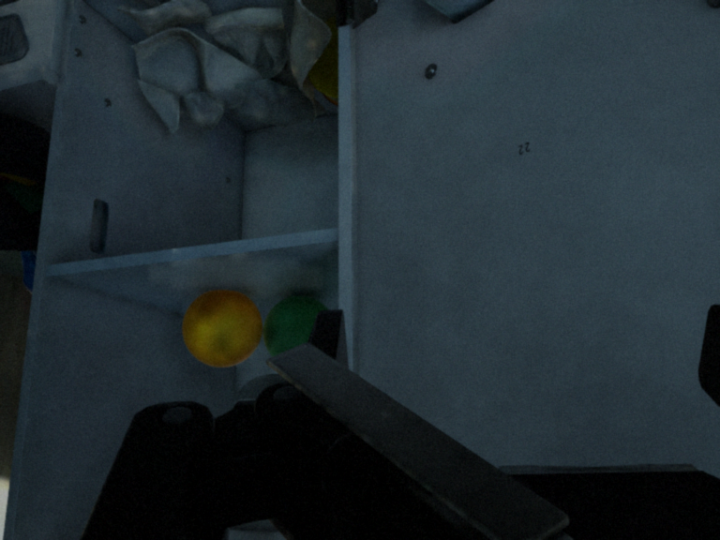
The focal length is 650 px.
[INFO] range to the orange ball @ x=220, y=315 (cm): 51.1
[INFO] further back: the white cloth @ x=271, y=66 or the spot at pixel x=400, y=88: white cloth @ x=271, y=66
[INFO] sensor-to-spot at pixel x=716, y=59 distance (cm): 25.2
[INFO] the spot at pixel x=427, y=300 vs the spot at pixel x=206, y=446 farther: spot at pixel x=427, y=300
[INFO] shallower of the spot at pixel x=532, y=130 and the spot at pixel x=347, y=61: spot at pixel x=532, y=130
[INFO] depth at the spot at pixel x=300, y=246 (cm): 41.2
